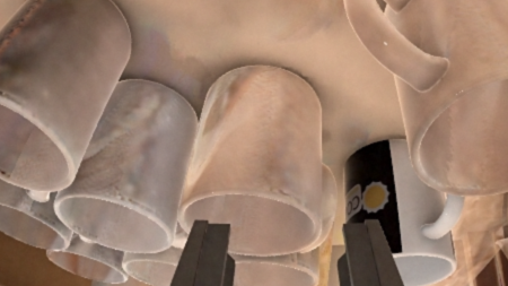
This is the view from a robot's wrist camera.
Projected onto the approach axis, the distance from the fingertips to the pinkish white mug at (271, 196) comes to 0.044 m.
